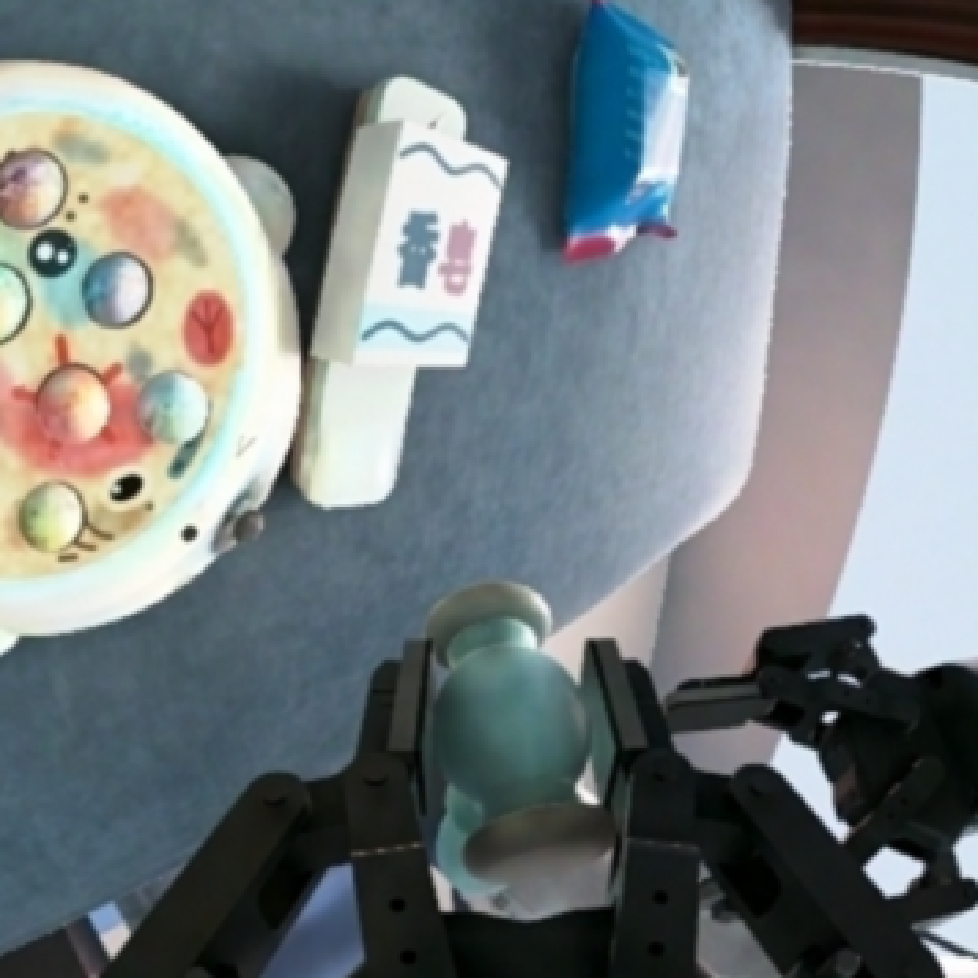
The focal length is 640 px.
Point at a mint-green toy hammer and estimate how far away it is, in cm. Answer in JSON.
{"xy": [494, 839], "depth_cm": 11.3}
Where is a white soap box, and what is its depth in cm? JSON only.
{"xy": [379, 297], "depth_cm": 23.3}
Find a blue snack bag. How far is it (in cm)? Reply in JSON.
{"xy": [628, 91], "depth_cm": 30.9}
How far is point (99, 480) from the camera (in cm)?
18.5
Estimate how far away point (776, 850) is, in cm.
9.3
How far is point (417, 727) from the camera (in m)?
0.123
